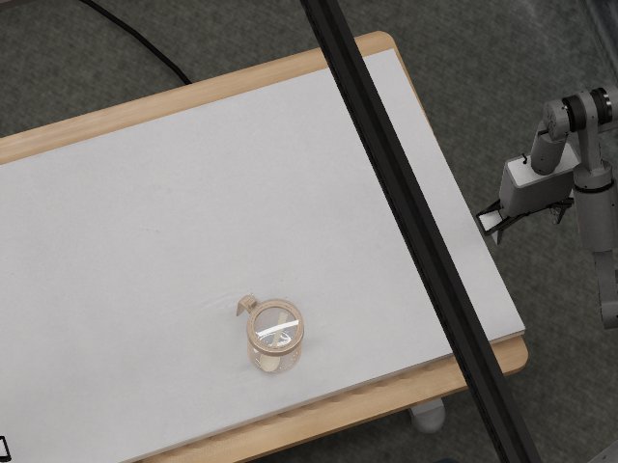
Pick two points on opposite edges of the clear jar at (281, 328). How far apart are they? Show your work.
True span: about 8.5 cm
Endpoints: (247, 338), (303, 322)
Span in the image = sqrt((303 - 247)^2 + (338 - 322)^2) = 58 px
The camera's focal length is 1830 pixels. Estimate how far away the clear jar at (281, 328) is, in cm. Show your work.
Depth = focal length * true span / span in the image = 1830 * 8.5 / 58 = 268.2 cm
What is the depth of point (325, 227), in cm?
275.4
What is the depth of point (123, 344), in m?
2.653
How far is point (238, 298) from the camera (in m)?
2.696
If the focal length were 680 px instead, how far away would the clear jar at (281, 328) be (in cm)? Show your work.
Depth = focal length * true span / span in the image = 680 * 8.5 / 58 = 99.7 cm
